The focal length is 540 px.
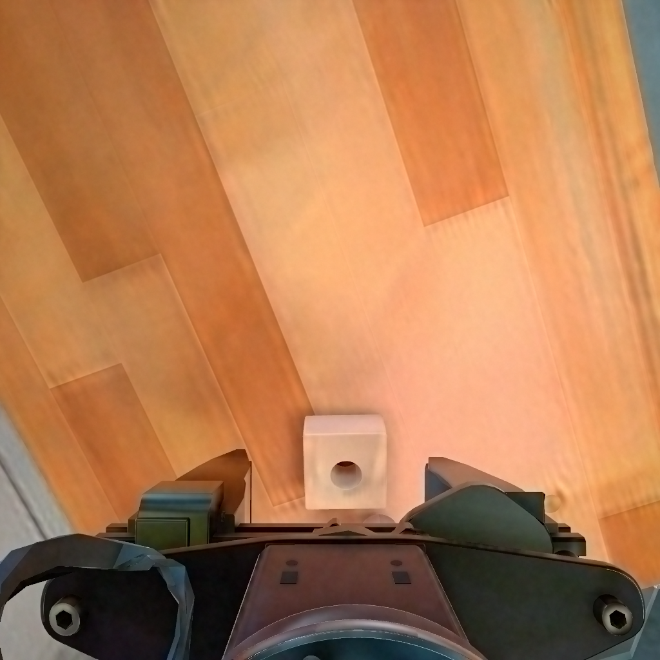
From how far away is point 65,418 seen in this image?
204mm

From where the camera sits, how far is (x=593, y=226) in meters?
0.186

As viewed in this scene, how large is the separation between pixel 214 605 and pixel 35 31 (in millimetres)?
178

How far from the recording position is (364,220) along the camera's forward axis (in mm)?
185

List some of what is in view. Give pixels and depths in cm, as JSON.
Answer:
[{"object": "light wooden block", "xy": [324, 481], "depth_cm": 19.1}]

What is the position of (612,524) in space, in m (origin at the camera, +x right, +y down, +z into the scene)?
(0.113, 0.078, 0.215)

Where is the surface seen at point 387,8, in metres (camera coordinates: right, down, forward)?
(0.018, -0.101, 0.169)

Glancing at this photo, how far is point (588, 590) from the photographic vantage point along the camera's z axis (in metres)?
0.091

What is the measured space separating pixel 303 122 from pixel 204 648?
0.492 feet

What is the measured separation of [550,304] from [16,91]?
194mm

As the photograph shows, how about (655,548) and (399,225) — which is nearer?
(399,225)

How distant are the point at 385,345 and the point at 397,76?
9.0 cm

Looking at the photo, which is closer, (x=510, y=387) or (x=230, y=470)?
(x=230, y=470)

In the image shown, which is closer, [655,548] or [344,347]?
[344,347]

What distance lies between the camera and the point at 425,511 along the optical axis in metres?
0.101

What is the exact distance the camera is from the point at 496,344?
0.644 feet

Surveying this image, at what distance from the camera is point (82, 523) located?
0.215 metres

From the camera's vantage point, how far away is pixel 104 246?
0.188 meters
